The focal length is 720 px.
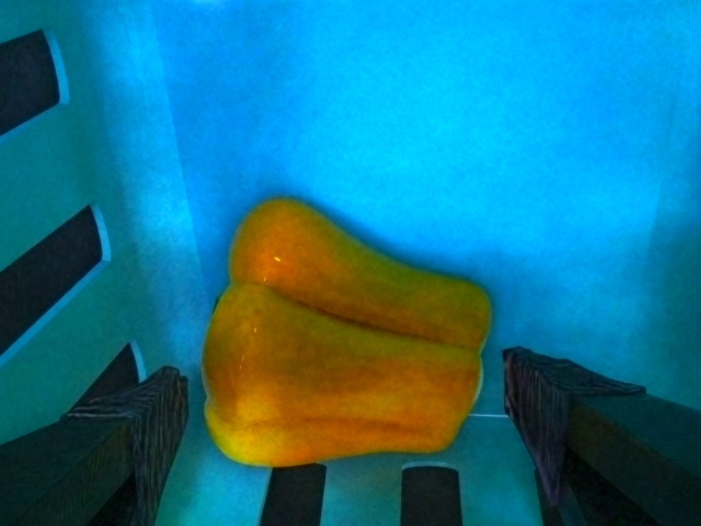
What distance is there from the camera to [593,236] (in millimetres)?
149

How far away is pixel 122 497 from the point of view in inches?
4.78

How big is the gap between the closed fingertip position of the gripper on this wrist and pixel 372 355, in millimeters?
9

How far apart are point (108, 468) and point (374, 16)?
88mm

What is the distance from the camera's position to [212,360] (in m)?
0.140

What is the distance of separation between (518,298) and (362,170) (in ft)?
0.148

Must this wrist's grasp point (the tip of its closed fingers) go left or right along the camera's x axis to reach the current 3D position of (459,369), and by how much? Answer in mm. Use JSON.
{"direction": "right", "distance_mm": 23}

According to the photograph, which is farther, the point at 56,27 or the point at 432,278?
the point at 432,278

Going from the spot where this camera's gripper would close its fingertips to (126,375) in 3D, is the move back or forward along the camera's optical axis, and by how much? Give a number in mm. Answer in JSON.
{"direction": "forward", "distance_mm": 36}

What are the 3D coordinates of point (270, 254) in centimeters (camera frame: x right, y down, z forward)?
(-1.5, -0.2, 13.8)

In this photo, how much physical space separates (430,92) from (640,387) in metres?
0.064

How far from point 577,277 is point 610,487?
4.8 centimetres

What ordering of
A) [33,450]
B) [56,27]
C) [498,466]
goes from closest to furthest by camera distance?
[33,450], [56,27], [498,466]

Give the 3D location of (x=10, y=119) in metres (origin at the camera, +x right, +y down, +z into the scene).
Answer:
(-0.070, -0.030, 0.149)

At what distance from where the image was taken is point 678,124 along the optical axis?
136 millimetres

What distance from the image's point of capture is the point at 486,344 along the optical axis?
165mm

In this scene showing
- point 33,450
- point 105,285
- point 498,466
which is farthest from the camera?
point 498,466

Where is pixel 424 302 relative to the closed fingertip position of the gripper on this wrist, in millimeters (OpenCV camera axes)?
(16, -15, 2)

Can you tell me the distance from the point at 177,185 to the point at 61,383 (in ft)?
0.150

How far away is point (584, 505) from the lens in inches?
4.65

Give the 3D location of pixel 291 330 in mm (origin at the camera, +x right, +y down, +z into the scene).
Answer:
(-11, 13, 136)

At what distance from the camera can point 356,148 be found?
0.143 m

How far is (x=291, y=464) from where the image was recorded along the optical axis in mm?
155

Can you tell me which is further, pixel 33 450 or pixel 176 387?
pixel 176 387

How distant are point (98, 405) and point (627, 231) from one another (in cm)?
10.7

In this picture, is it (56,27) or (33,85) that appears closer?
(56,27)

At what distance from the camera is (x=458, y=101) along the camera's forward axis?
13.7 centimetres
